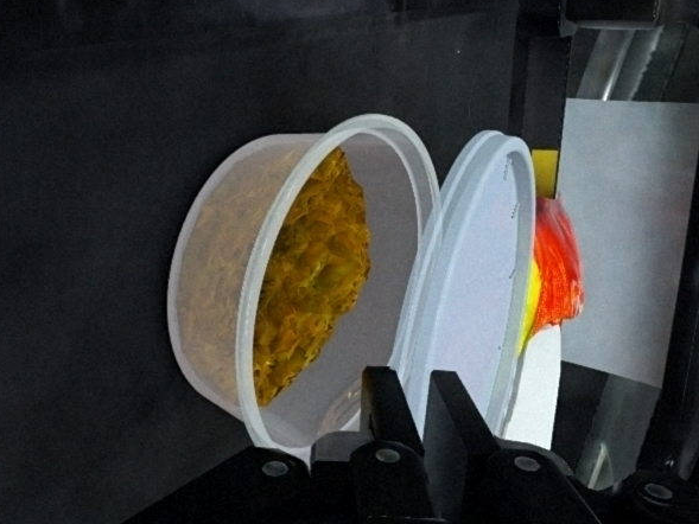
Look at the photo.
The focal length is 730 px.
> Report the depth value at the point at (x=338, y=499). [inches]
Around 4.5 in.
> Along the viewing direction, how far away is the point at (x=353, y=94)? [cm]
Around 28.7 cm.
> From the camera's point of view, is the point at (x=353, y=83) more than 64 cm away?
No.
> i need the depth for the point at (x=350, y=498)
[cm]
Around 11.4 cm.
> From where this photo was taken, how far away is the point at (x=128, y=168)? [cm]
Around 19.7 cm.
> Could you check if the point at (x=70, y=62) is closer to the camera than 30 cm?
Yes.
